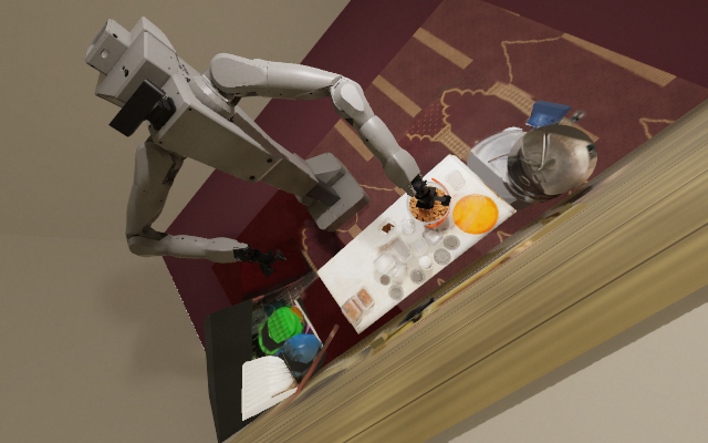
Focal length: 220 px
Q1. the depth at the orange round lid located at (465,217)? Use a full sentence.
A1. The distance between the camera and the orange round lid located at (465,217) comes out to 114.1 cm.

Q2. Identify whichever of the spot at pixel (224,132) and the spot at pixel (345,187) lies farther from the camera. Use a full sentence.
A2. Of the spot at pixel (224,132) and the spot at pixel (345,187), the more distant from the viewpoint is the spot at pixel (345,187).

Q3. the spot at pixel (330,203) further than 300 cm from cam
A3. no

Q4. depth from camera for the spot at pixel (306,191)
Use a full sentence.
A4. The estimated depth of the spot at pixel (306,191) from the camera is 151.0 cm.

Q5. Length of the straight line joining the orange round lid located at (465,217) and the spot at pixel (345,187)? Use a full sentence.
A5. As the crow flies, the orange round lid located at (465,217) to the spot at pixel (345,187) is 104.5 cm.

Q6. Please tell me the depth of the spot at pixel (235,246) as seen from the camera. Use a full sentence.
A6. The spot at pixel (235,246) is at a depth of 104.4 cm.

